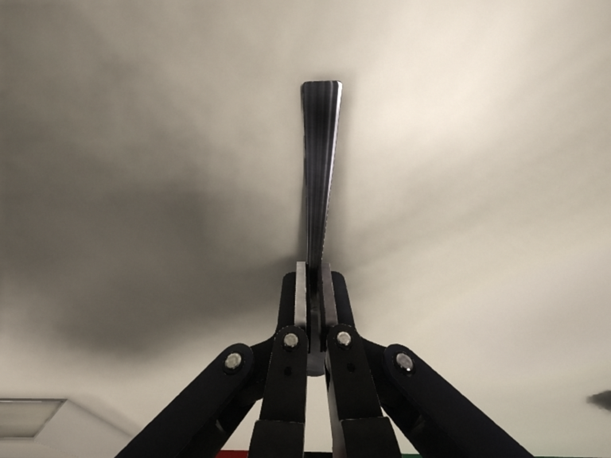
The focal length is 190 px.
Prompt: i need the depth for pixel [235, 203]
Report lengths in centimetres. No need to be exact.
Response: 10 cm.

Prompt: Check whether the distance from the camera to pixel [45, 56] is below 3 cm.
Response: No.

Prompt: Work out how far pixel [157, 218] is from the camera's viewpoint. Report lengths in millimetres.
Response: 102 mm.

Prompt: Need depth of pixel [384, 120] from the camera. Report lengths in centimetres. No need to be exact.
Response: 8 cm.

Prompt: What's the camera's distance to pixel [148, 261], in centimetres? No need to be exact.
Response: 12 cm.

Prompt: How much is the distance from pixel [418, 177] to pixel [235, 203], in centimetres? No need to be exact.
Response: 9 cm.

